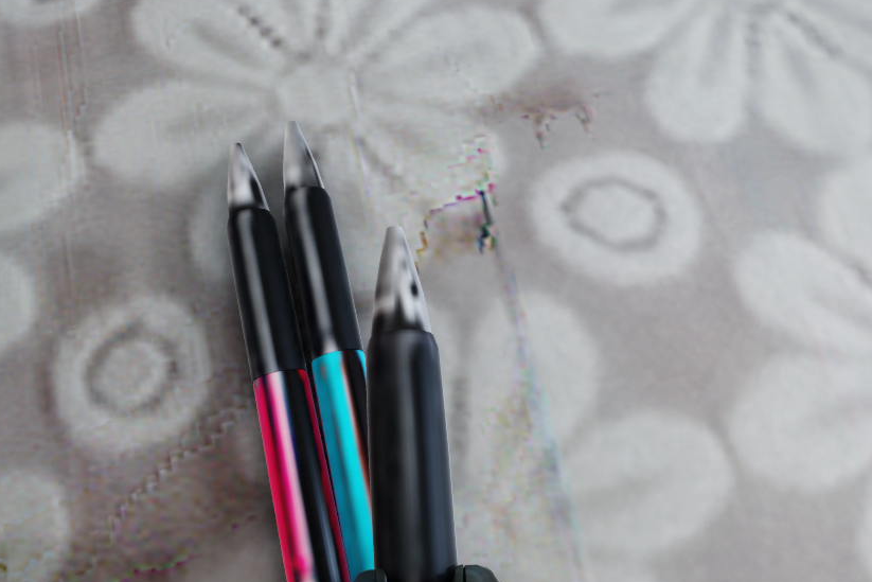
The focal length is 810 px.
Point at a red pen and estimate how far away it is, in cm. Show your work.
Position in the image: (310, 546)
Edges: (276, 522), (336, 512)
Size in the image = sqrt((336 - 276)**2 + (522 - 512)**2) = 61 px
Real size ~ 1.0 cm
Depth = focal length * real size / size in the image = 810 * 1.0 / 61 = 13.3 cm
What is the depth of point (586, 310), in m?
0.160
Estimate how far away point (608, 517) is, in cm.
14.8
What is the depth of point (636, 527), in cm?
14.7
